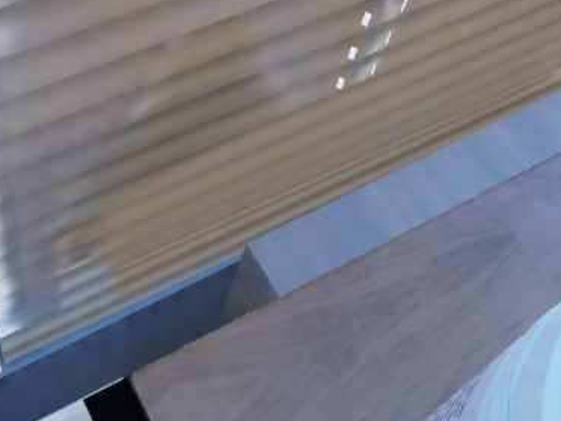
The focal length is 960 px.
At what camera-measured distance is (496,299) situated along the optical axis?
44.0 centimetres

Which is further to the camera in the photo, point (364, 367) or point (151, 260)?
point (151, 260)

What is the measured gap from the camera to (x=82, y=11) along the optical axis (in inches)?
9.88

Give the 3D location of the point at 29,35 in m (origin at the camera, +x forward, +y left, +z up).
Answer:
(0.247, 0.067, 0.046)

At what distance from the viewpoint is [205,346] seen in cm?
40.5

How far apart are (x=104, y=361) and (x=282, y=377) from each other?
0.16 metres

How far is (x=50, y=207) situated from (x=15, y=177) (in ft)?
0.10

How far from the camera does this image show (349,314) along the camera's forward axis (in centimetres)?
42.4

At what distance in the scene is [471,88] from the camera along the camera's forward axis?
0.48 meters

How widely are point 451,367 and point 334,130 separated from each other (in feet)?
0.37

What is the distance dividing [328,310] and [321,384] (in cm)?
3.3

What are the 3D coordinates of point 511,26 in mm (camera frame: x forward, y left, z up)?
(439, -105, 84)

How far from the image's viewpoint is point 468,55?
437 millimetres

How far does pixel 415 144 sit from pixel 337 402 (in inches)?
6.36

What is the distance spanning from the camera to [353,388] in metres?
0.41

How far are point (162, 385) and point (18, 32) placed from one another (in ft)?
0.63

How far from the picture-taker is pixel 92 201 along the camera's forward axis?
360mm

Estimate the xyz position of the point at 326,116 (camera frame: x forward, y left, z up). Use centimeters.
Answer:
(40.9, -2.0, 4.0)

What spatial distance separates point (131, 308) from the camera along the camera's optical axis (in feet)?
1.59
